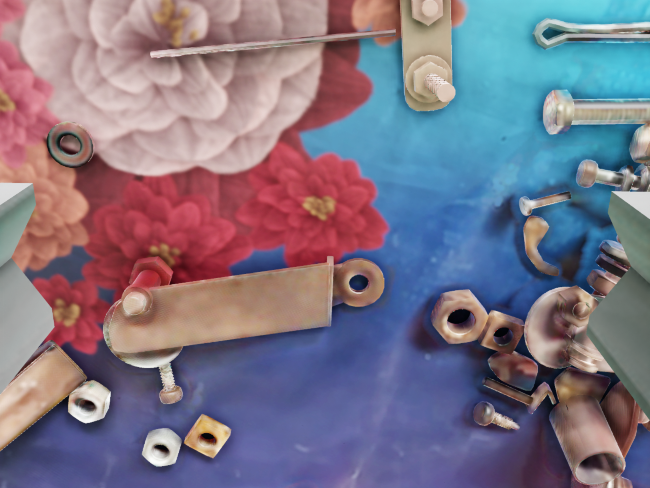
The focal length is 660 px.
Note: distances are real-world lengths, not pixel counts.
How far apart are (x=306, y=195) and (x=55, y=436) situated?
14.0 cm

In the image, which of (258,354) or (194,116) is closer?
(194,116)

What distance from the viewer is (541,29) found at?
0.659 ft

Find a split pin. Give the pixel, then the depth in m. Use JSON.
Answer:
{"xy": [629, 33], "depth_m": 0.202}

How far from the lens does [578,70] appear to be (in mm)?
208

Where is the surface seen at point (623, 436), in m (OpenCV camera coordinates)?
(0.107, 0.069, 0.238)

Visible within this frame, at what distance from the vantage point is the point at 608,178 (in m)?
0.213

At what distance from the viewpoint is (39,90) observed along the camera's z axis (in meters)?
0.211

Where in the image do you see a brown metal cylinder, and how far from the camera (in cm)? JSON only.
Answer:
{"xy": [584, 439], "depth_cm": 23.2}

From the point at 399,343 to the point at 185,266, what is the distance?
8.3 cm

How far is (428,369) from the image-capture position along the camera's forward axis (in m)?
0.248

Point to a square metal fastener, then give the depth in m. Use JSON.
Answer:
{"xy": [192, 439], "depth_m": 0.254}

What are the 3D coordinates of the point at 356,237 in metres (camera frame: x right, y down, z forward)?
(0.011, -0.002, 0.229)

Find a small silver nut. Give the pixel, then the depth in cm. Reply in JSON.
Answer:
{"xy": [96, 403], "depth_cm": 24.5}

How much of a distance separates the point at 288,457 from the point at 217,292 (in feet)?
0.277

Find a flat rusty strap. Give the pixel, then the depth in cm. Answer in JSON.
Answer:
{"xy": [144, 326], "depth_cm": 22.0}

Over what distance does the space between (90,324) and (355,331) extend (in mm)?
97

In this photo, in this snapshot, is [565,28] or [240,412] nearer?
[565,28]

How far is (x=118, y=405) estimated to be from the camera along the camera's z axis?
255mm

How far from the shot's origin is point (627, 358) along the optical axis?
0.270ft

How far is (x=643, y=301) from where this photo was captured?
0.085 m

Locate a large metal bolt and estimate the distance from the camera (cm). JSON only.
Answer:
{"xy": [612, 113], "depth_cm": 20.3}

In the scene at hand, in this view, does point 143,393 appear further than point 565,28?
Yes
